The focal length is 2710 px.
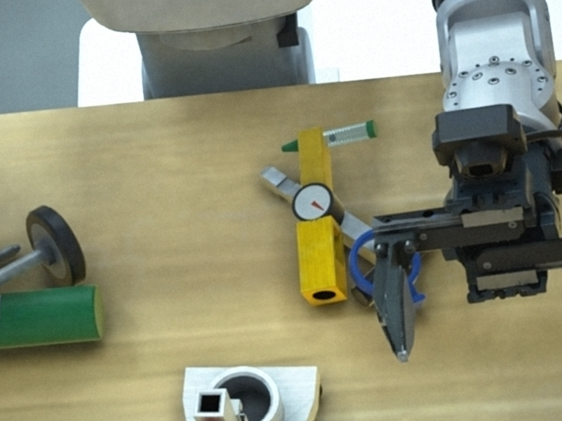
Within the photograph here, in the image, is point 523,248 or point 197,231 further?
point 197,231

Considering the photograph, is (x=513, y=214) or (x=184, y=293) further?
(x=184, y=293)

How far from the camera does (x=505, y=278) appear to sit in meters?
1.310

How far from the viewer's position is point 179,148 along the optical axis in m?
1.547

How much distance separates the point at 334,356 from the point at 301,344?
2.0cm

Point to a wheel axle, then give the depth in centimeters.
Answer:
(59, 260), 147.4 centimeters

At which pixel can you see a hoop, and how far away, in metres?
(365, 287), 1.443 metres

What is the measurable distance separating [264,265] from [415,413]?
0.131m

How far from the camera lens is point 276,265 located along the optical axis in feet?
4.874

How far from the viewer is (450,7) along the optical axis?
1.428 meters

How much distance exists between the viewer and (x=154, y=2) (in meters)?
1.502

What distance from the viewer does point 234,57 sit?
1.579 metres

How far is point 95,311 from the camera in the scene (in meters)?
1.453

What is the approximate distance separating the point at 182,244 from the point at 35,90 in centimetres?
112.1

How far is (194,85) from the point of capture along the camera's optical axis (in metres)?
1.597

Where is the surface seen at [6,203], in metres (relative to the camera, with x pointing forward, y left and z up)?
(1.541, 0.156, 0.004)

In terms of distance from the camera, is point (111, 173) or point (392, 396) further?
point (111, 173)

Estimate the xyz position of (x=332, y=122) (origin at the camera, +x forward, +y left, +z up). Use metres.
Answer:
(1.542, -0.030, 0.050)

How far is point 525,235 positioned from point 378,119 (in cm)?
21.8

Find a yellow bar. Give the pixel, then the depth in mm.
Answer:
(315, 249), 1456 mm
